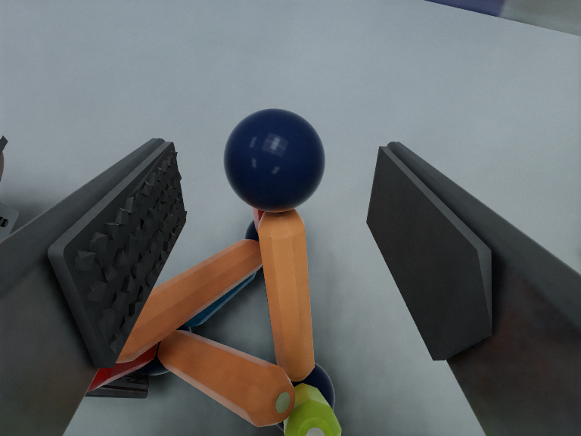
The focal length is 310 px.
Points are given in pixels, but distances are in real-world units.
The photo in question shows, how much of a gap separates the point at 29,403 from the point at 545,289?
6.2 centimetres

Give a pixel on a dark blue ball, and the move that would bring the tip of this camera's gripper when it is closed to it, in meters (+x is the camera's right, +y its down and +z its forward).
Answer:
(265, 147), offset (-0.004, -0.010, -0.002)

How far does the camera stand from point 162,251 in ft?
0.241

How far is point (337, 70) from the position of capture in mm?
239

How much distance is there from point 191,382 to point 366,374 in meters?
0.096

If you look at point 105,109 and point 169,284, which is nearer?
point 169,284

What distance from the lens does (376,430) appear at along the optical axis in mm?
163

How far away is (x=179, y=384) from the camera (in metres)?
0.178

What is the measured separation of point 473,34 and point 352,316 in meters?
0.233

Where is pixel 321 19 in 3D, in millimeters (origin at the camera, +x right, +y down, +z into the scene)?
(25, -165, 257)

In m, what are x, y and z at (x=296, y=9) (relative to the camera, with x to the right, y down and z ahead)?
(0.005, -0.176, 0.263)

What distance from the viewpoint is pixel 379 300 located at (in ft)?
0.603

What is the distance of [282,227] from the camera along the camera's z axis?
0.354 ft

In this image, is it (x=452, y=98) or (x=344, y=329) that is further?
(x=452, y=98)

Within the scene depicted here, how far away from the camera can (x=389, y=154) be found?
0.257 feet

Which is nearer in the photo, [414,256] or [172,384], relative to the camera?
[414,256]

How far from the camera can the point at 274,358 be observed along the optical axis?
0.178m

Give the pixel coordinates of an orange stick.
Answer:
(290, 244)

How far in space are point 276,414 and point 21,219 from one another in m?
0.232
